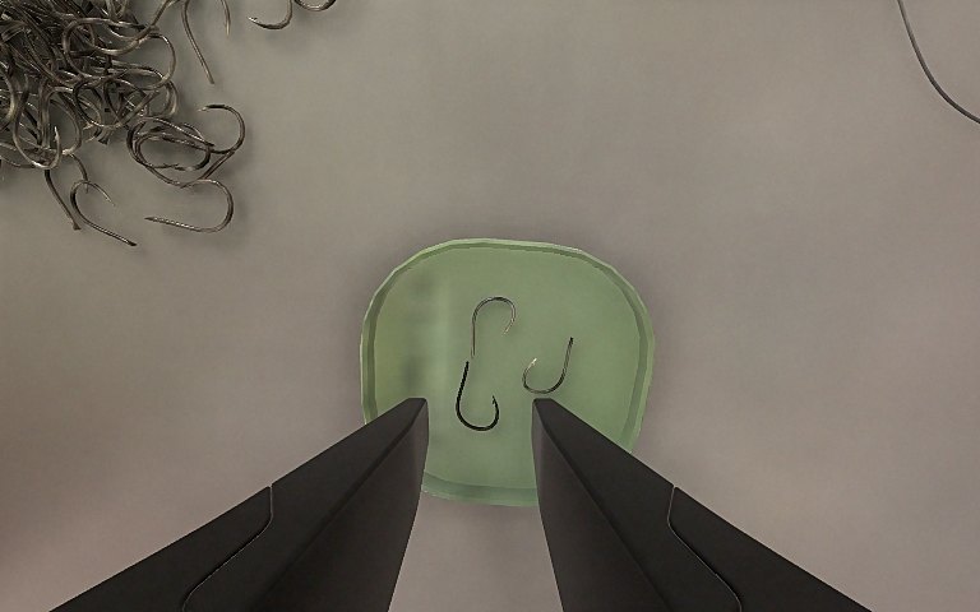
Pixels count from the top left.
- Is the pointing axis of your fingers within 10 mm of the green shallow dish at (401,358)?
- no
- offset fingertips→the spot at (135,510), gripper frame, all three axes
- 100 mm to the left, then 38 mm down, then 14 mm forward
- Determine the lateral and vertical displacement of the end effector required to align it with the fishing hook near (17,120) in the tool frame.
- 90 mm to the left, then 62 mm up
- What translation, sideways and vertical only, points the jaws at the spot at (914,338)?
- 101 mm to the right, then 16 mm up
- Which way and how far, on each of its three axes, should the hand travel to reach the spot at (438,323)?
- 10 mm to the left, then 20 mm up, then 9 mm forward
- How far in front of the end effector tip, along its axis, is the fishing hook near (17,120)?
- about 6 mm
